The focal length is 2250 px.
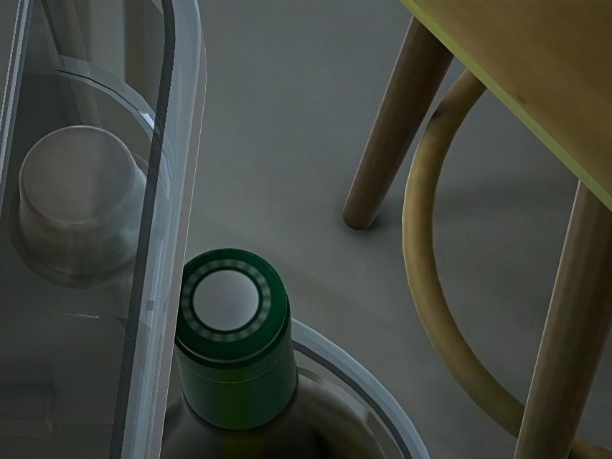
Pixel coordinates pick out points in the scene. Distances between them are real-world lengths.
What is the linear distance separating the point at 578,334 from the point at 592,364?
0.112 feet

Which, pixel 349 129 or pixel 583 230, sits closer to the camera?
pixel 583 230

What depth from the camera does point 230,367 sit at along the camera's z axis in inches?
19.82

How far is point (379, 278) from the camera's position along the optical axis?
1511mm

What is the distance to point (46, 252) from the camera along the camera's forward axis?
1.746 feet

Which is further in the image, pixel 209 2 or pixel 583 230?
pixel 209 2

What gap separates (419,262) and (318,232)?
0.24 metres

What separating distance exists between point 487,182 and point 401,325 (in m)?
0.12

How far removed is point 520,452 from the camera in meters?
1.21

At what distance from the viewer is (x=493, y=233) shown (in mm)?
1522

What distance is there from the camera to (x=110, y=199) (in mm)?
520

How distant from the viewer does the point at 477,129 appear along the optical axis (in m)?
1.56

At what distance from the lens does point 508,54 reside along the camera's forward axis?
906 millimetres

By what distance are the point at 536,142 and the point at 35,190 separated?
1.05m

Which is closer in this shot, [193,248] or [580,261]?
[580,261]

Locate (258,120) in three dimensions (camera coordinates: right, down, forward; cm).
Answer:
(-3.3, -7.6, 156.6)

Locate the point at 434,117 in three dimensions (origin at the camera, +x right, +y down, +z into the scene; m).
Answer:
(0.076, -0.066, 1.337)
